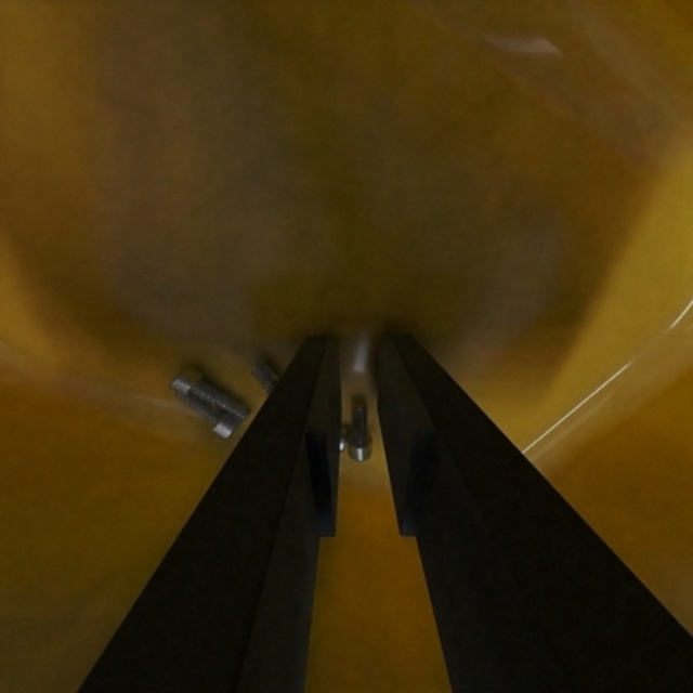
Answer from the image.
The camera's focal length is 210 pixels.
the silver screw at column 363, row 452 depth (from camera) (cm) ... 7.3
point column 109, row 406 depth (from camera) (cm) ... 7.3
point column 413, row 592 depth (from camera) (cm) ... 7.0
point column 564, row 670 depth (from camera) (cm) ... 1.2
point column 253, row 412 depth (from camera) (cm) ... 7.9
